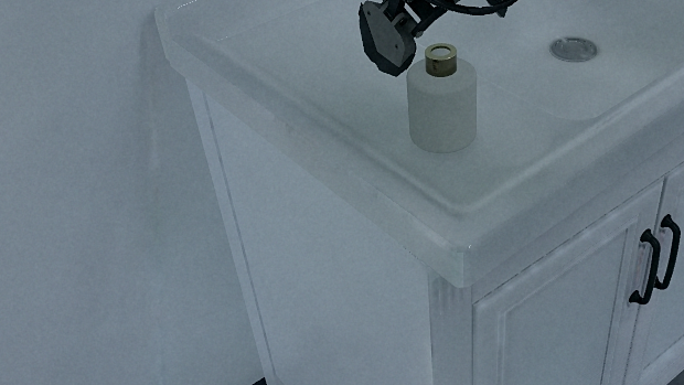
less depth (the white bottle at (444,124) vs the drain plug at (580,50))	the white bottle
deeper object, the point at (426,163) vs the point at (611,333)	the point at (611,333)
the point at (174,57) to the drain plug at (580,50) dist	22.2 inches
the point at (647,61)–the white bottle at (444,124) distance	19.6 inches
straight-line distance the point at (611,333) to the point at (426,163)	16.8 inches
